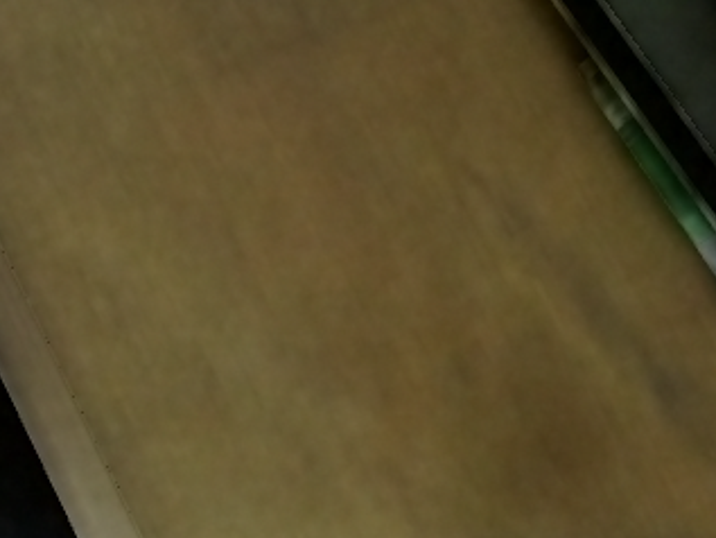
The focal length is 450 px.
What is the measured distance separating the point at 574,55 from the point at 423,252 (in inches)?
3.01

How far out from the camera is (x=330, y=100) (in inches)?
5.89

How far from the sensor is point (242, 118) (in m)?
0.15

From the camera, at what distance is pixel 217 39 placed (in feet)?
0.52

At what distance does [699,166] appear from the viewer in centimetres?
11.1

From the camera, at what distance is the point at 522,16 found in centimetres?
14.3

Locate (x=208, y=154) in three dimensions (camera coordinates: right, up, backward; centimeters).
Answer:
(-4.2, 3.2, -15.4)

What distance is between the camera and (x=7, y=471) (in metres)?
0.17

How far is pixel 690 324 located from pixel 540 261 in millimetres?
48

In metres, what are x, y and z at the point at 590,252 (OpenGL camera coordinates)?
(0.071, 0.004, -0.127)

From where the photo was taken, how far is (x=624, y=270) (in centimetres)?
12.4

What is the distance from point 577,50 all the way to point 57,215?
0.17 m

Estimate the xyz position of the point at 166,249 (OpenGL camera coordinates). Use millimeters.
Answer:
(-55, 3, -151)

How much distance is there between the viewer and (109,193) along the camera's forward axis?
15.7 centimetres

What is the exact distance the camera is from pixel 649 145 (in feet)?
0.40

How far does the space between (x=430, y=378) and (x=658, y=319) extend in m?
0.07

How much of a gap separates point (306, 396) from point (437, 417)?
4.0cm

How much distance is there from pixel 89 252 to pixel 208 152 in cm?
4.7
